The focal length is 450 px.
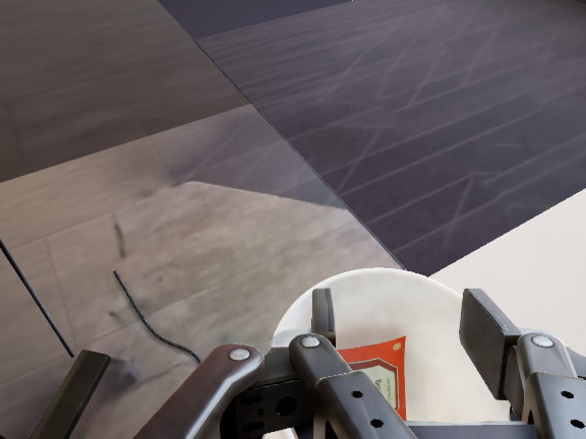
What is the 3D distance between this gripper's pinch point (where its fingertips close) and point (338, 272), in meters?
1.222

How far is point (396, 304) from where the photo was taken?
0.198m

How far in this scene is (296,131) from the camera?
1.868 m

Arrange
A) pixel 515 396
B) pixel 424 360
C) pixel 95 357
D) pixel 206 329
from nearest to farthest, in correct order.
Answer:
pixel 515 396, pixel 424 360, pixel 95 357, pixel 206 329

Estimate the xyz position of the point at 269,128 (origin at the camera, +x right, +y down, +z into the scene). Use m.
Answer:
(-0.099, -0.382, 1.885)

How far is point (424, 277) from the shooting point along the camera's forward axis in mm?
184

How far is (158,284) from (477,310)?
4.314 ft

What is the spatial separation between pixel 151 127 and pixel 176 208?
0.510m

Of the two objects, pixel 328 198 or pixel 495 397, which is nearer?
pixel 495 397

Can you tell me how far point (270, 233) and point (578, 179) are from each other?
1.177 meters

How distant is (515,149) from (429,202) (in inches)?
19.74

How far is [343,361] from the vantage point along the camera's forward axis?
11.0 cm

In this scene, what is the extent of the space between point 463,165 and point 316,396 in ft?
5.761

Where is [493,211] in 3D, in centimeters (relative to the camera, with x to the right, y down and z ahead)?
(70.4, -2.7, 153.9)

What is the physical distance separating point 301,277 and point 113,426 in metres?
0.620

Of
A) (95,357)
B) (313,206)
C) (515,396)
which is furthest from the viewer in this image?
(313,206)

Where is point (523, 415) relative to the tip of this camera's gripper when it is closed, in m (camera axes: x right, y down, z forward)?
(0.015, 0.012, -0.065)

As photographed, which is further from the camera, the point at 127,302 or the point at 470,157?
the point at 470,157

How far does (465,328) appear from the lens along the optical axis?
0.520ft

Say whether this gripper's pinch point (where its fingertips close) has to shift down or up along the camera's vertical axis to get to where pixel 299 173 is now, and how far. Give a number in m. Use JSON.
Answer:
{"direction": "up", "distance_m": 0.209}

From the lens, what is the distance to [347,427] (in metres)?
0.083

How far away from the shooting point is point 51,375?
1182 millimetres

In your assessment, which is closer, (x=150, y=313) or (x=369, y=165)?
(x=150, y=313)

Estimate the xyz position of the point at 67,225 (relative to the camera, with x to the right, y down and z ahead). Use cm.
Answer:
(-75.3, 1.9, 153.6)

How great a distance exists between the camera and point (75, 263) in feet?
4.674

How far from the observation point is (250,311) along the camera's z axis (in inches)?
50.95

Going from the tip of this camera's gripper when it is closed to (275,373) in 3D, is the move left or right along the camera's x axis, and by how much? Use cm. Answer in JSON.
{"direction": "left", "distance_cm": 4.3}
